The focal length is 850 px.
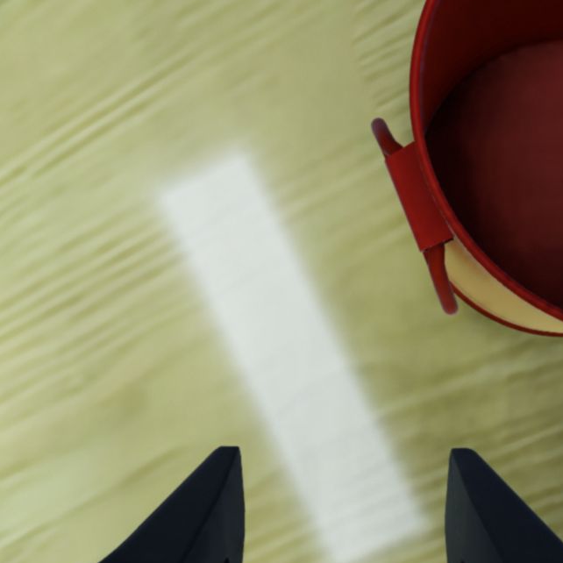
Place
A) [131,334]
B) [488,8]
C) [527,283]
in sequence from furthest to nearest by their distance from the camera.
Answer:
[131,334] > [527,283] > [488,8]

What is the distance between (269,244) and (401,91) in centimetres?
6.6

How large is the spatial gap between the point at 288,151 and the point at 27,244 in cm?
9.5

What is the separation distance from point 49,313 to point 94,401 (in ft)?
0.110

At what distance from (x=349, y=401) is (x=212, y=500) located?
185 millimetres

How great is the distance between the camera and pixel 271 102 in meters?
0.284

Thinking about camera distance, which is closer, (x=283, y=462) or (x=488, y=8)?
(x=488, y=8)

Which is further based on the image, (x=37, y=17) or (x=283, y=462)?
(x=37, y=17)

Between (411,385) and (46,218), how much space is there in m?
0.135

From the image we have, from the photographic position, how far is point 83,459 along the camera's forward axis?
0.944ft

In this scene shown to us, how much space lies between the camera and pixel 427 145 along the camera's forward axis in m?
0.273

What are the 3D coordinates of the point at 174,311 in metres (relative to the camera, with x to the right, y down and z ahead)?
(-0.035, 0.010, 0.286)

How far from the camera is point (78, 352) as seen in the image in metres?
0.290

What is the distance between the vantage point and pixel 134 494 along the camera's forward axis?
0.933 ft

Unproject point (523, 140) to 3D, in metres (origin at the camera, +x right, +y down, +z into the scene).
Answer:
(0.077, -0.045, 0.269)

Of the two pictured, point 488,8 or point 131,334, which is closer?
point 488,8

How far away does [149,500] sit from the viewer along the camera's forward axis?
0.284 meters

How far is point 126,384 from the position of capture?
0.287 meters

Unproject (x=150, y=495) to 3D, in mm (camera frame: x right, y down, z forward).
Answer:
(-43, 71, 284)

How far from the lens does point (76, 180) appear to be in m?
0.293

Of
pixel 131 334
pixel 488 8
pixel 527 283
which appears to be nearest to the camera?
pixel 488 8

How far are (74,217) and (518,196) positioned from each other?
0.148m

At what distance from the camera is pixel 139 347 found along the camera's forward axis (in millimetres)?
287
